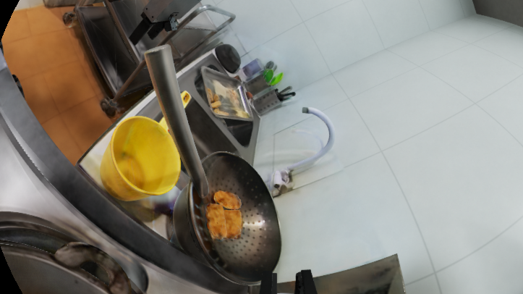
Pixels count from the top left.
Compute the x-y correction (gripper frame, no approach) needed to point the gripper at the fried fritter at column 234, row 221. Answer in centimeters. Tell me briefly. You'd move 10.9 cm to the left and 10.5 cm down.
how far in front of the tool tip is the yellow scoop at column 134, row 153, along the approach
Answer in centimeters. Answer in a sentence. The along-axis distance from the fingertips to the yellow scoop at column 134, row 153 works out to 26.7 cm.
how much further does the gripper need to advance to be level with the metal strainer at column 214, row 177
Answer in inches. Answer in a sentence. The metal strainer at column 214, row 177 lies ahead of the gripper tips, along the gripper axis, by 13.1 in.
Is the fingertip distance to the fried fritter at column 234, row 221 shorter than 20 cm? no
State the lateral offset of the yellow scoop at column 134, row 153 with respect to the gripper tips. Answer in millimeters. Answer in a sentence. The lateral offset of the yellow scoop at column 134, row 153 from the gripper fingertips is 329 mm to the left.
